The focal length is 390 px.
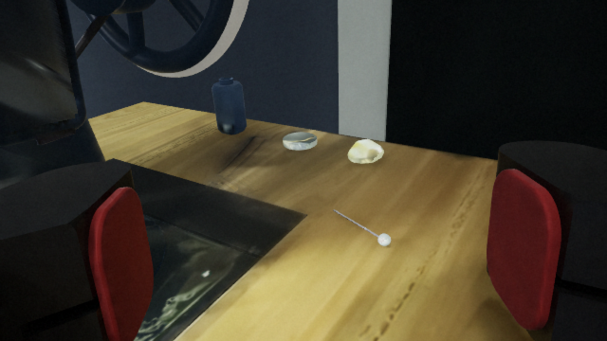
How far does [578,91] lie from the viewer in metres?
0.63

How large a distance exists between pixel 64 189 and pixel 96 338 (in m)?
0.04

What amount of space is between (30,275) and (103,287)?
0.045 ft

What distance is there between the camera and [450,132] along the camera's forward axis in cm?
75.3

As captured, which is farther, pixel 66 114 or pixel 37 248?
pixel 66 114

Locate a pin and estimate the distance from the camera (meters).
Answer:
[382, 242], 0.191 meters

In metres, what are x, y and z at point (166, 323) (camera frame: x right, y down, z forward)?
(-0.055, 0.061, 0.156)

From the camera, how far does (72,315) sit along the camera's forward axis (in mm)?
80

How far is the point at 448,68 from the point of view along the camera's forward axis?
709 mm

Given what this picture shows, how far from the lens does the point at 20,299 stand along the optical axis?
0.238 feet

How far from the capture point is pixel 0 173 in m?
0.14

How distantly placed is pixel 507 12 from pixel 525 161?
650 mm

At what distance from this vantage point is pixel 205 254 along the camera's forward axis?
19.5cm

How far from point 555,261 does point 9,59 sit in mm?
161

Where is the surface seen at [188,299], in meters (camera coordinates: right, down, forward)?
(-0.049, 0.055, 0.168)

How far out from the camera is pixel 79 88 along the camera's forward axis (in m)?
0.15

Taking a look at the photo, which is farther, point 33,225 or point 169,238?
point 169,238

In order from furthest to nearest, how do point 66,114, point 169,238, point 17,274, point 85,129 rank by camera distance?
1. point 169,238
2. point 85,129
3. point 66,114
4. point 17,274
